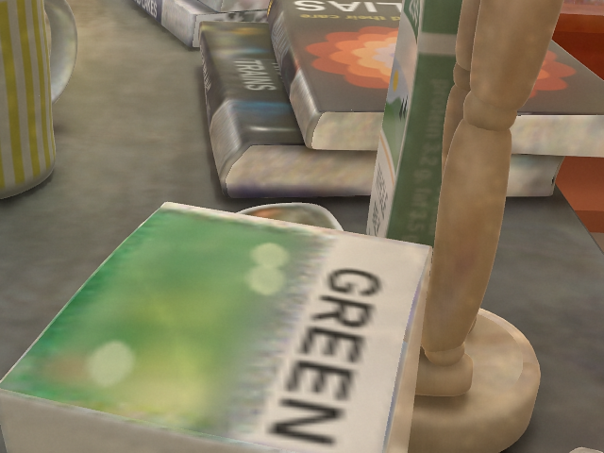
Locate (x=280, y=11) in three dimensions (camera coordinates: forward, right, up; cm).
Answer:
(53.2, -1.3, 13.2)

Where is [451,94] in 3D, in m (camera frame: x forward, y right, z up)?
(0.255, 0.044, 0.039)

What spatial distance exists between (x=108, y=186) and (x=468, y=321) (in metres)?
0.222

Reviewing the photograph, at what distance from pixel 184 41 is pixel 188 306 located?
459mm

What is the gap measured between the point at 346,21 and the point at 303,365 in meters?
0.370

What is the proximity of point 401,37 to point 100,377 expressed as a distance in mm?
208

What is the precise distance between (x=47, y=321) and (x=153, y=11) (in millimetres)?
414

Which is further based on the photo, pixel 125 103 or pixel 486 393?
pixel 125 103

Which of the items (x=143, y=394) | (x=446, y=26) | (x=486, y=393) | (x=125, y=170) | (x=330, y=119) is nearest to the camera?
(x=143, y=394)

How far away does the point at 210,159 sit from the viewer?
44.9 centimetres

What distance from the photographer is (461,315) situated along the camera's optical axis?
9.59 inches

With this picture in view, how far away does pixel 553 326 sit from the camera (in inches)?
13.02

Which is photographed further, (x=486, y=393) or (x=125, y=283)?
(x=486, y=393)

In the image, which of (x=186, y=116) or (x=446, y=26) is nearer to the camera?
(x=446, y=26)

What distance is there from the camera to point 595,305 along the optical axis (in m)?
0.346

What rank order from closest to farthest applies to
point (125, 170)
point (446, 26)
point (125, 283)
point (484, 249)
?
1. point (125, 283)
2. point (484, 249)
3. point (446, 26)
4. point (125, 170)

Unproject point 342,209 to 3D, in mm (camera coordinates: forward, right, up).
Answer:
(406, 19, 8)

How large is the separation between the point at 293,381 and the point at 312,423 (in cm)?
1.2

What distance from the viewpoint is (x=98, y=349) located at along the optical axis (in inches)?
6.93

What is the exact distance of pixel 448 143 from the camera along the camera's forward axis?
0.258 m

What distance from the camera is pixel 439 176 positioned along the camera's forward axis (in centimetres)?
31.2

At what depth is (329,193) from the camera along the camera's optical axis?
1.357 ft

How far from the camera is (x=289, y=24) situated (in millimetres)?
502
